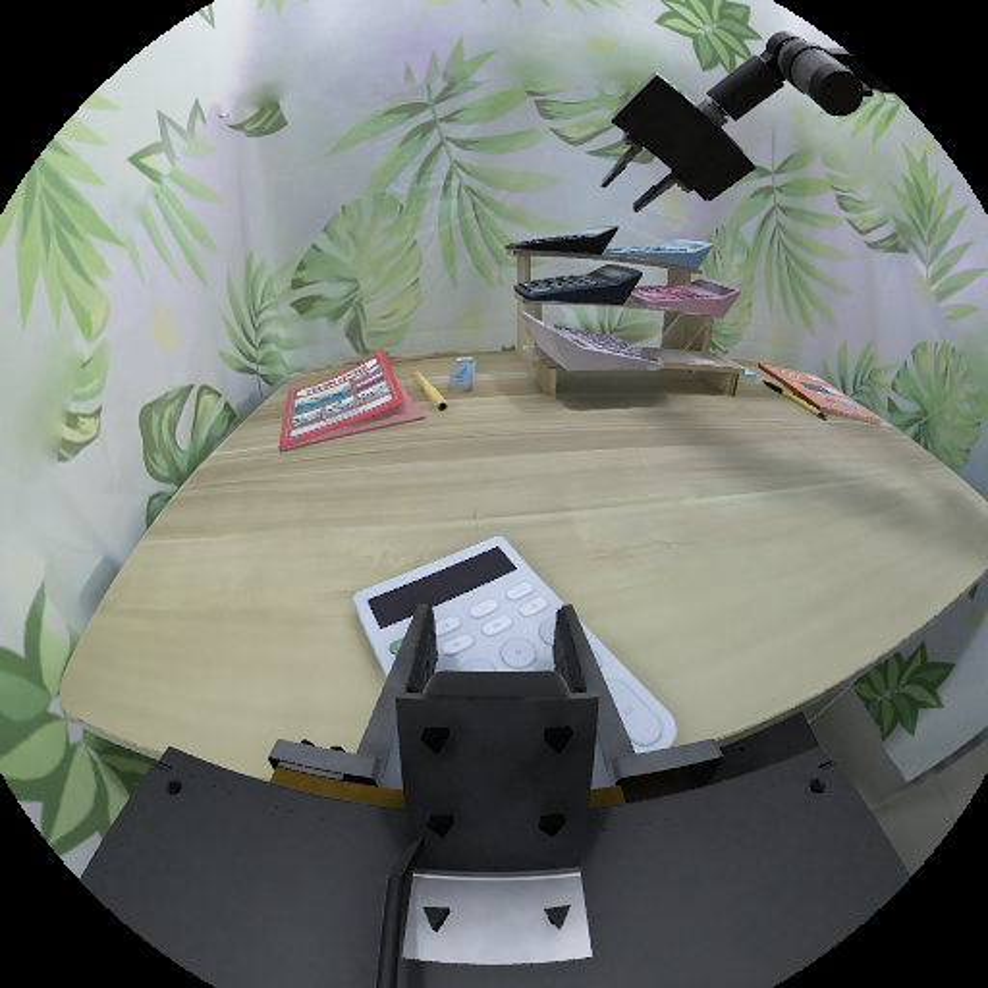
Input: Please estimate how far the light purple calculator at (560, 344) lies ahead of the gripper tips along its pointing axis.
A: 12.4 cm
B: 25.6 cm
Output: B
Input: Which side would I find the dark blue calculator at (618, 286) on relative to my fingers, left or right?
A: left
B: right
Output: B
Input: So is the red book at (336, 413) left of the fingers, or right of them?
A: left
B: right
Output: A
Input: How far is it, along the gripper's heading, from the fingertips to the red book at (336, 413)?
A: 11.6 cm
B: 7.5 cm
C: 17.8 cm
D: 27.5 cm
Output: D
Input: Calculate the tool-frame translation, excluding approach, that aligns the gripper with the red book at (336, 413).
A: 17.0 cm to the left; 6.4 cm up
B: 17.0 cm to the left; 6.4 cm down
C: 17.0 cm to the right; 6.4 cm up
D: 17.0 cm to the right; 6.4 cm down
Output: A
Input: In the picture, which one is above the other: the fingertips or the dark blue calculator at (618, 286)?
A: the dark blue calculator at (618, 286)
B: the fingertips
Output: A
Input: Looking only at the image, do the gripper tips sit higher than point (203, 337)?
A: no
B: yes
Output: A
